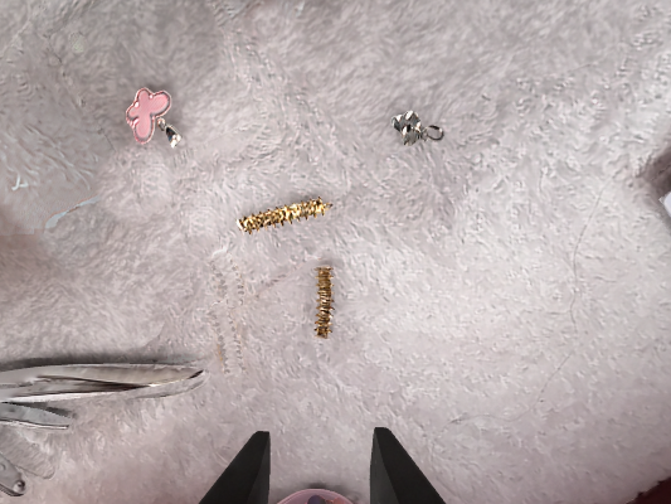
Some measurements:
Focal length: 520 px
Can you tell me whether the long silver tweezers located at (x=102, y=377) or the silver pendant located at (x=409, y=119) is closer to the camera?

the silver pendant

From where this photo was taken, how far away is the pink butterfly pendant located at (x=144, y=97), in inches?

~5.5 inches

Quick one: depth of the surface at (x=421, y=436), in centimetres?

~18.4 centimetres

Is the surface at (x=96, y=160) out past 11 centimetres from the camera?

yes

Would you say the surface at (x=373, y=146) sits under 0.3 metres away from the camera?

yes

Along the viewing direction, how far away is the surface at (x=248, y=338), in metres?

~0.171 metres

